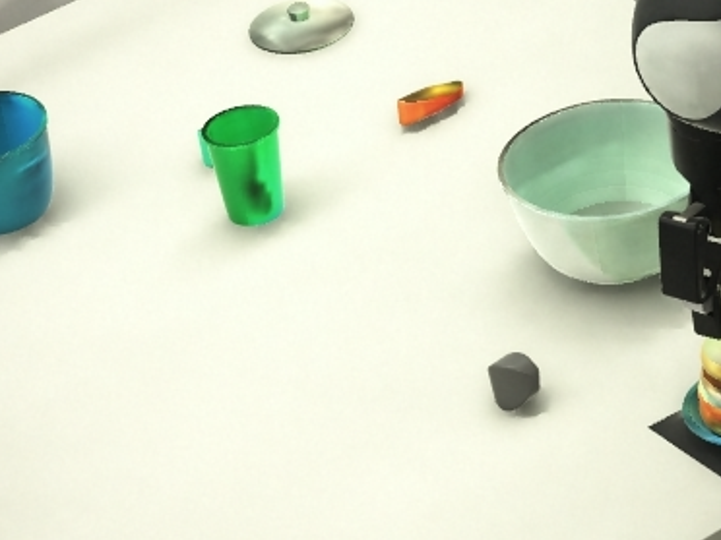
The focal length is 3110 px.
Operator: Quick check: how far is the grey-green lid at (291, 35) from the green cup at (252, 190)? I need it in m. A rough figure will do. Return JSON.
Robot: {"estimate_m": 0.3}
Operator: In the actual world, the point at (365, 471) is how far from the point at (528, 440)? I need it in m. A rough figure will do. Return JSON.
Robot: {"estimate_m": 0.1}
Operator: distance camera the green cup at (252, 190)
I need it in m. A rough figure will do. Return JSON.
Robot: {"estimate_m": 2.4}
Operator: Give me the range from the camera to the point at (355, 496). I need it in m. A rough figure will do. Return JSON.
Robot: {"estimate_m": 2.1}
